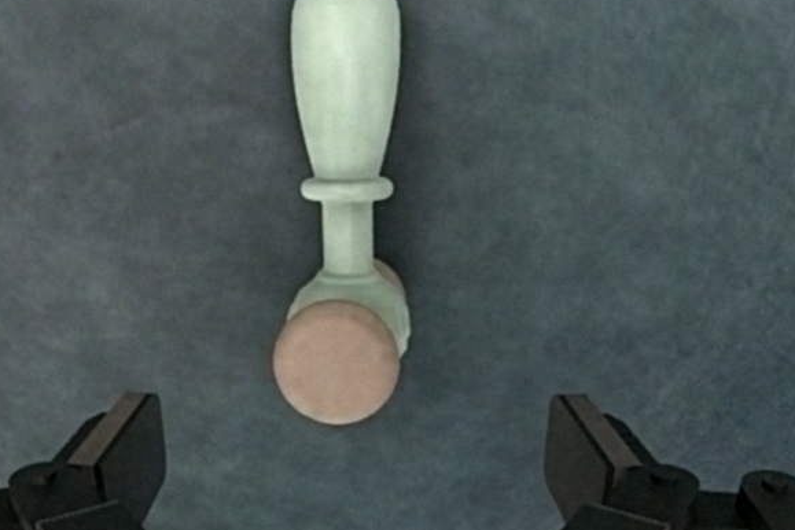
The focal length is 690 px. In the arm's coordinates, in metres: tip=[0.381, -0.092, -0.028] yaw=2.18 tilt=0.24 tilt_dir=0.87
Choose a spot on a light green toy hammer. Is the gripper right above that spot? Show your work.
Light green toy hammer: at (348, 302)
Spot straight below the gripper: (349, 365)
Offset right in the image ≈ 0.000 m
Offset up in the image ≈ 0.014 m
Image right, in the arm's axes = (cos(yaw), sin(yaw)) = (cos(2.18), sin(2.18)) = (-0.572, 0.820)
Image up, in the arm's axes = (-sin(yaw), cos(yaw)) = (-0.820, -0.572)
Move = offset right · image right + offset up · image up = 0.000 · (-0.572, 0.820) + 0.014 · (-0.820, -0.572) = (-0.011, -0.008) m
Target = tip + move = (0.381, -0.092) + (-0.011, -0.008) = (0.370, -0.100) m
Length of the move = √((-0.011)² + (-0.008)²) = 0.014 m
Lined up (within 0.02 m)? 0.014 < 0.02, so yes
